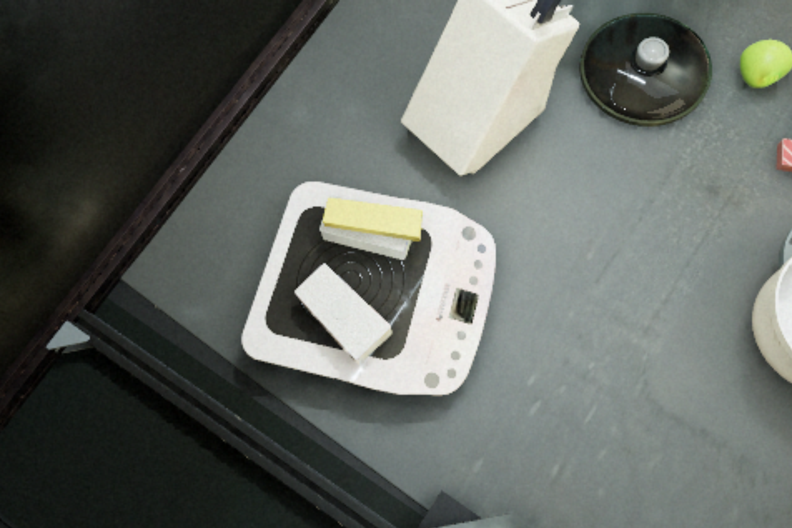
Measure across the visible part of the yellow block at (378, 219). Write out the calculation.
Actual size ≈ 7.5 cm
Endpoints: (324, 212), (420, 225)
Apparent size = √((420 − 324)² + (225 − 212)²) = 97 px
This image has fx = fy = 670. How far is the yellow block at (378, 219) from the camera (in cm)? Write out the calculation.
Distance from the camera = focal length × actual size / apparent size = 670 × 7.5 / 97 = 51.8 cm
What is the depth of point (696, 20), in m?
0.615
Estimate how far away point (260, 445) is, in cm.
51.4
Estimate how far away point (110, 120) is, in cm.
50.3
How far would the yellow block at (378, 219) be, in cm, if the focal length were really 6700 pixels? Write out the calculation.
Distance from the camera = focal length × actual size / apparent size = 6700 × 7.5 / 97 = 518.0 cm
